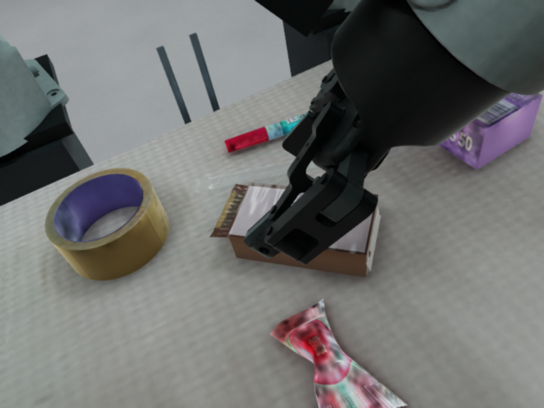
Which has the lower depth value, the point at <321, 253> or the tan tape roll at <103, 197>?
the point at <321, 253>
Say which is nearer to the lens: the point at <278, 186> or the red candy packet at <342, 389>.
the red candy packet at <342, 389>
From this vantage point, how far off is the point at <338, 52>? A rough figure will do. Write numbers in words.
twenty centimetres
